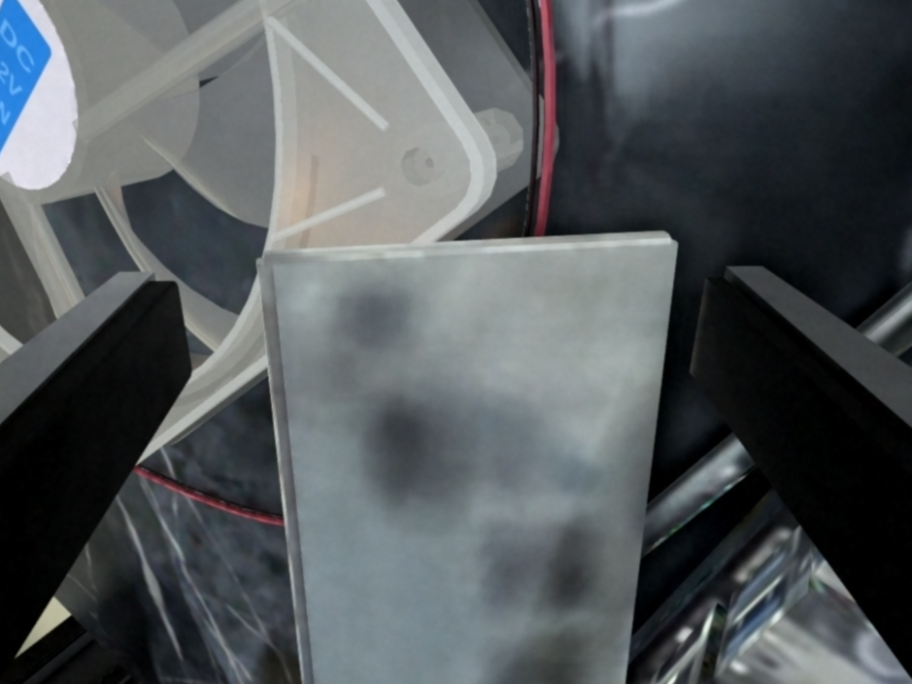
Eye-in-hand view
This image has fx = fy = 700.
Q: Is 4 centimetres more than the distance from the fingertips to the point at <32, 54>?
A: No.
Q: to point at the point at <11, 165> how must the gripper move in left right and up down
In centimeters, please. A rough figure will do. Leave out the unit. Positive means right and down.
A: (-7, -1)
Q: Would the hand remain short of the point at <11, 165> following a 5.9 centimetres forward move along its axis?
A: No.
